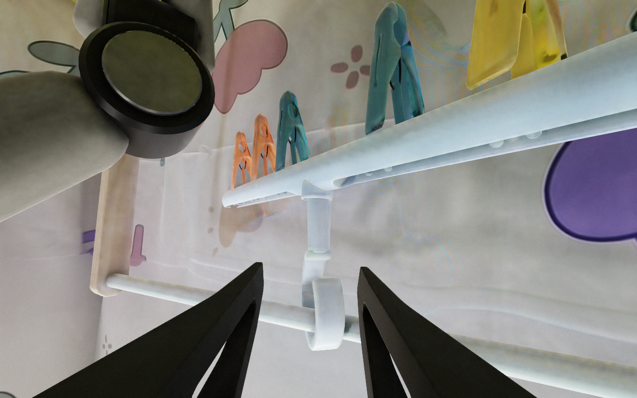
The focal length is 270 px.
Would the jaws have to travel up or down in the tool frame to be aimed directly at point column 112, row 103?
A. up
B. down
A. up
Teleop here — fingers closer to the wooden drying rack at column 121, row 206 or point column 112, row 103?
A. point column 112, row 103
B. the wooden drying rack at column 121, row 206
A. point column 112, row 103
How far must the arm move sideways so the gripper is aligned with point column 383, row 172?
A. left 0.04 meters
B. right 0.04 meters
B. right 0.04 meters
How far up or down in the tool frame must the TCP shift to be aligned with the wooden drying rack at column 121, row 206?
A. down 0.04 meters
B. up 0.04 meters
A. down 0.04 meters
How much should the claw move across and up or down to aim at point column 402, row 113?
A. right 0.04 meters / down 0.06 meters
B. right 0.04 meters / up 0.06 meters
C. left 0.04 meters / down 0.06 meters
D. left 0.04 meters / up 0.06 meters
B. right 0.04 meters / up 0.06 meters
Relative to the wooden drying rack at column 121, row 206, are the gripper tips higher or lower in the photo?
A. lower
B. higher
A. lower
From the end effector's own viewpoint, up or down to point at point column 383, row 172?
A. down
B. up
B. up
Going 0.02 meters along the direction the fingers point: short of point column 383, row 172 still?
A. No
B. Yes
B. Yes
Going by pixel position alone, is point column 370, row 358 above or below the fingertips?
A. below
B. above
A. below
